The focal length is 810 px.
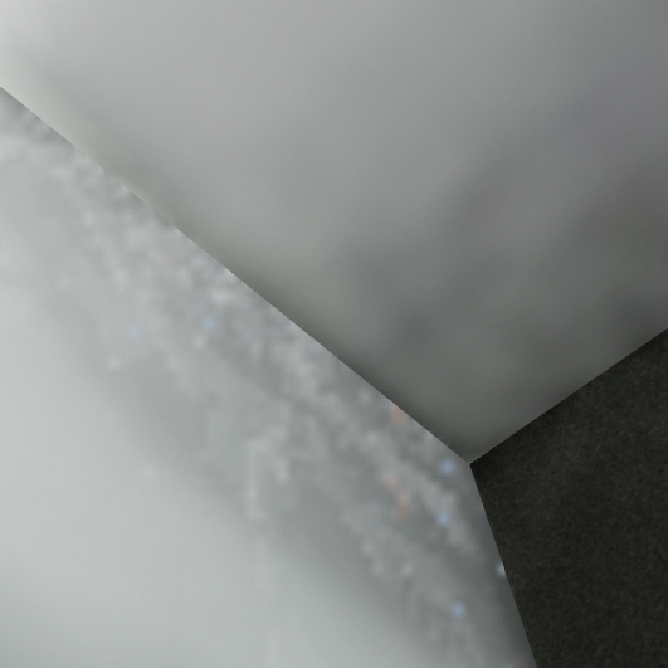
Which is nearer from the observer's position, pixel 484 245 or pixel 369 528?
pixel 369 528

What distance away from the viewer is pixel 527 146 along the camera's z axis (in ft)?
7.822

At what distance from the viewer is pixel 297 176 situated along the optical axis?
2366 millimetres

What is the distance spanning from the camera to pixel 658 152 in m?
2.440

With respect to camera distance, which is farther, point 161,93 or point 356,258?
point 356,258

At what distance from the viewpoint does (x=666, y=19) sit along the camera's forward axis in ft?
7.237

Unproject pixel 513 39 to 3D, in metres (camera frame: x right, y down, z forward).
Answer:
(0.491, -0.803, 2.195)

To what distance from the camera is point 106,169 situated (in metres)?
2.292

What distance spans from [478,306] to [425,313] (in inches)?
7.04

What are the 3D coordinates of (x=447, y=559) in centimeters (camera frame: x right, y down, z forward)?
(33.9, 67.5, 243.7)

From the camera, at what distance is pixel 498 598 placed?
2.552 m

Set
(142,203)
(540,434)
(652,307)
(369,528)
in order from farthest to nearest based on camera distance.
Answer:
(540,434) → (652,307) → (142,203) → (369,528)

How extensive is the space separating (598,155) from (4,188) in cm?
167.0

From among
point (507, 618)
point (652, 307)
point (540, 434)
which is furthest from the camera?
point (540, 434)

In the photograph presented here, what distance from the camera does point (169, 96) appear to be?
2188mm

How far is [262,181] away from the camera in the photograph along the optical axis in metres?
2.363

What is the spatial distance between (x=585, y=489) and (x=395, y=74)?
147.8 centimetres

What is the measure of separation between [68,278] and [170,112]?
65.0 centimetres

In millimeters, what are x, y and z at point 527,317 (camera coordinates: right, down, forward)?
(658, -56, 2753)

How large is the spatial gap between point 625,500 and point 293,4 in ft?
5.859

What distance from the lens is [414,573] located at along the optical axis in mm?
2217

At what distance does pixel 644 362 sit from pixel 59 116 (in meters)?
2.062

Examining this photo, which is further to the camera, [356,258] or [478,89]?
[356,258]
